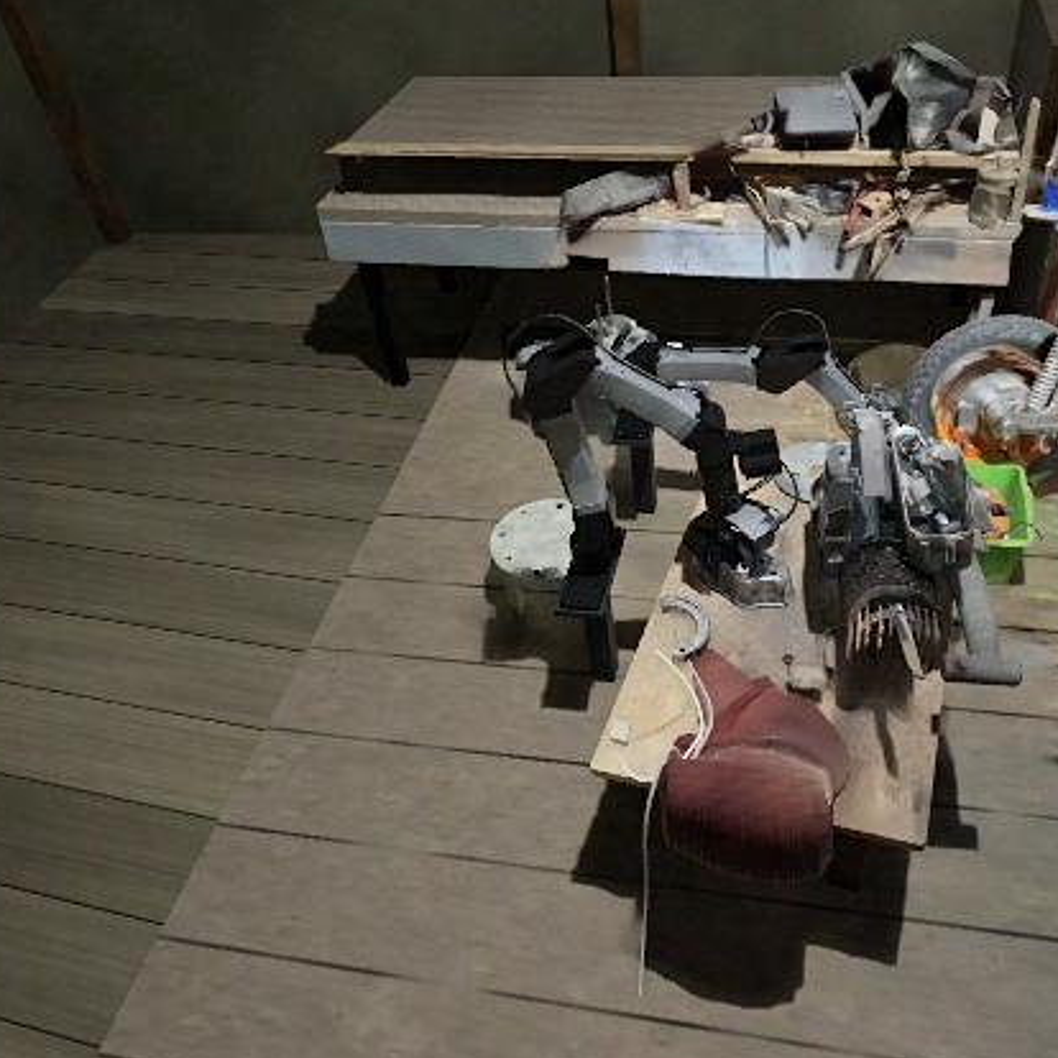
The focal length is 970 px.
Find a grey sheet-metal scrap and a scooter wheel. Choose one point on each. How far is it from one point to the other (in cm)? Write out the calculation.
Grey sheet-metal scrap: at (913, 88), depth ≈ 182.8 cm
Scooter wheel: at (1028, 422), depth ≈ 188.4 cm
Difference across the image ≈ 66.6 cm
Depth difference = 188.4 - 182.8 = 5.6 cm
Distance = √(difference across the image² + depth difference²) = √(66.6² + 5.6²) = 66.8 cm
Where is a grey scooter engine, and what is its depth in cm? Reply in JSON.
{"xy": [880, 560], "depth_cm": 131.5}
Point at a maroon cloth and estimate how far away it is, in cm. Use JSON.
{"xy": [793, 750], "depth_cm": 131.1}
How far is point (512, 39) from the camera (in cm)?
273.6
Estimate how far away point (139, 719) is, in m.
1.882
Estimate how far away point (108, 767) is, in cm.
180.8
